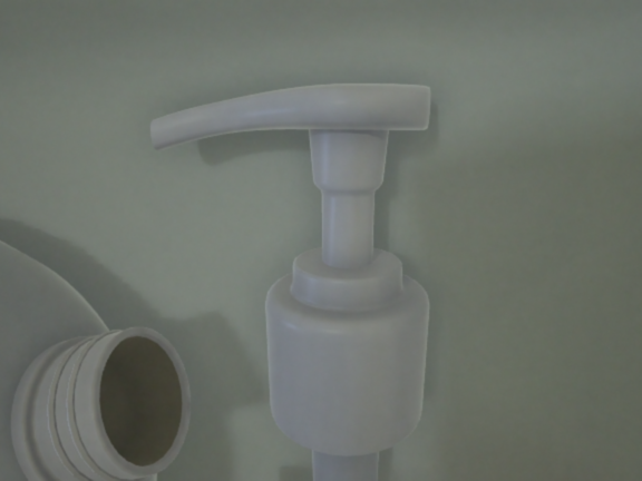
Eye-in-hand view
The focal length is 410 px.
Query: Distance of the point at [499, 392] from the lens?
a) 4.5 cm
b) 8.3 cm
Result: b
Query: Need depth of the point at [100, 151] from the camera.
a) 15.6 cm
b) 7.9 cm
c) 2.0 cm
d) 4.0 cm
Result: b
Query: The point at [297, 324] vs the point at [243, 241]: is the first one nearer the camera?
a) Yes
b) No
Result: a
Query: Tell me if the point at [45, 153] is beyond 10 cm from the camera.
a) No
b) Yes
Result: a
